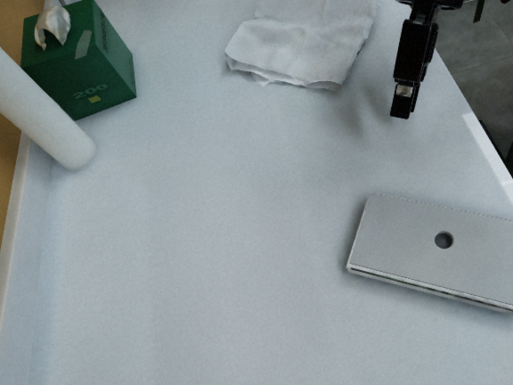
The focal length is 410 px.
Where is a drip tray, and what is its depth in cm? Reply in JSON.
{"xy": [389, 251], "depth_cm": 45.1}
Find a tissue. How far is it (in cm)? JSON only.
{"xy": [45, 20], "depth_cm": 56.6}
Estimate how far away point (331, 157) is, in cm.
55.3
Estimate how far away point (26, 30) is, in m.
0.61
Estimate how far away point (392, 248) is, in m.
0.45
